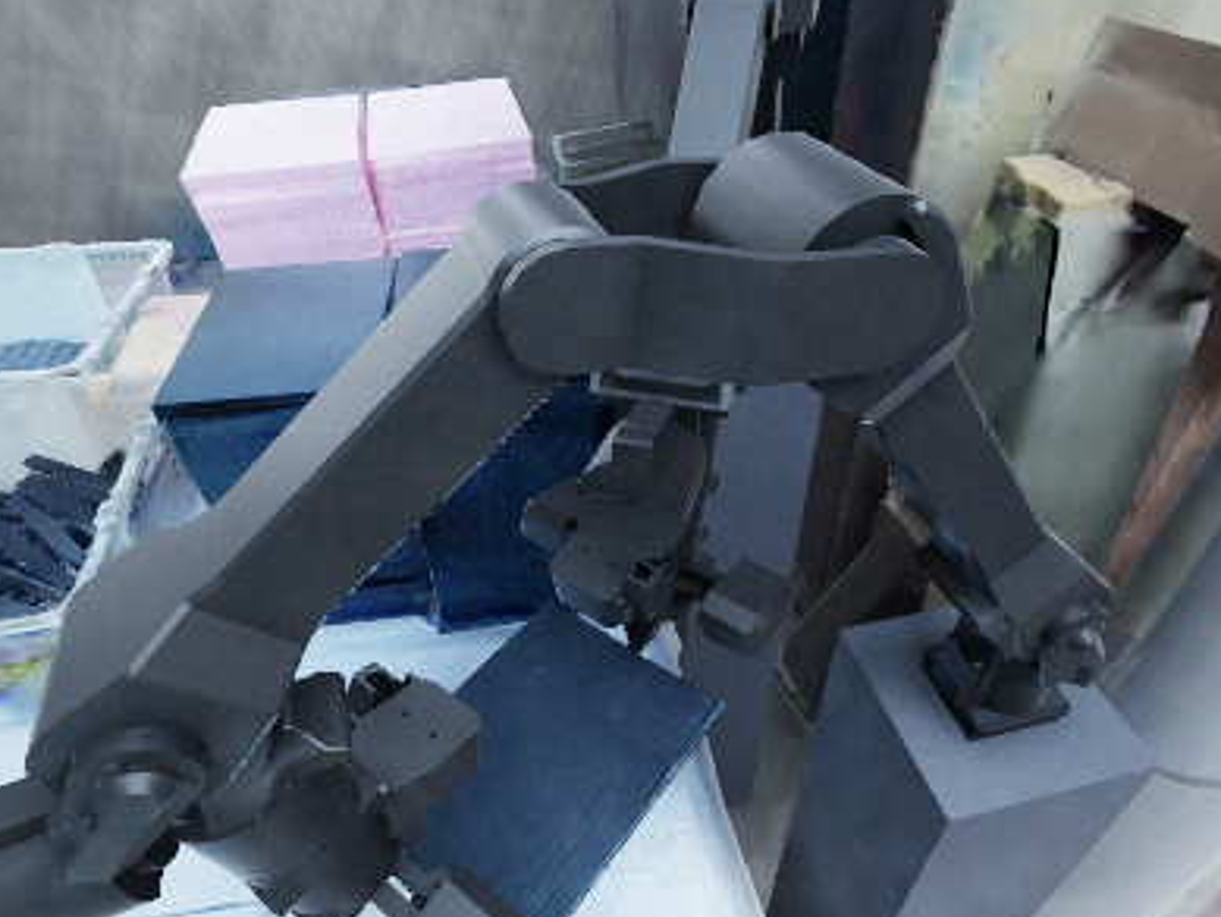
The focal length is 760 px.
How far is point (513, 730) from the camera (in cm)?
50.3
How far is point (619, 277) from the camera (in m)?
0.190
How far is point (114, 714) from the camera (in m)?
0.212
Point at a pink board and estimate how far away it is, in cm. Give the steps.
Location: (481, 111)
Edges: (367, 130), (517, 109)
Size in the image = √((517 - 367)² + (130 - 109)²) = 151 px
Real size ≈ 15.7 cm
Depth = focal length × real size / size in the image = 760 × 15.7 / 151 = 79.0 cm
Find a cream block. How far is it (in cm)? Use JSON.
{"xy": [1043, 186], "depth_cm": 73.8}
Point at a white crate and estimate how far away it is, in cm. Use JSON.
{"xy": [95, 303], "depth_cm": 111.6}
